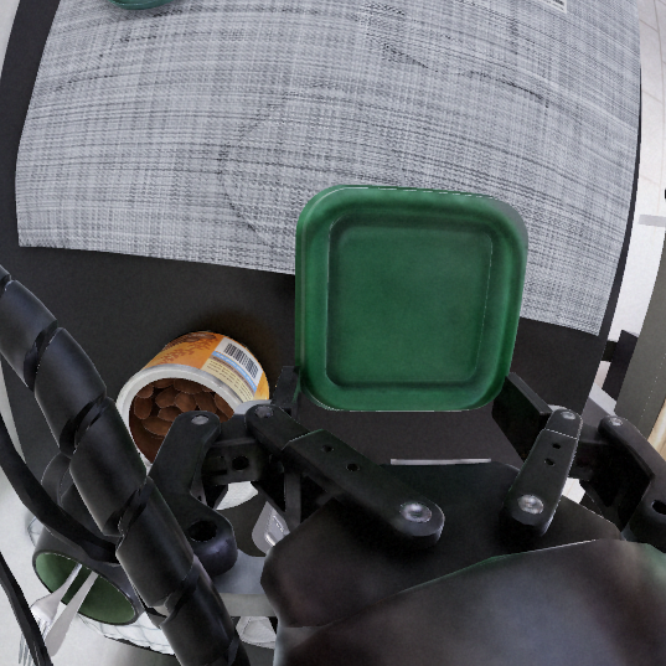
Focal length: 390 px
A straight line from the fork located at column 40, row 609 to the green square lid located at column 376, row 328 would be 12 inches long.
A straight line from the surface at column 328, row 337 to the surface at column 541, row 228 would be 7 inches long.
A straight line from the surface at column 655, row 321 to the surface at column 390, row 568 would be 19 inches long.
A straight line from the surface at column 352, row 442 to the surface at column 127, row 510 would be 9 inches long.
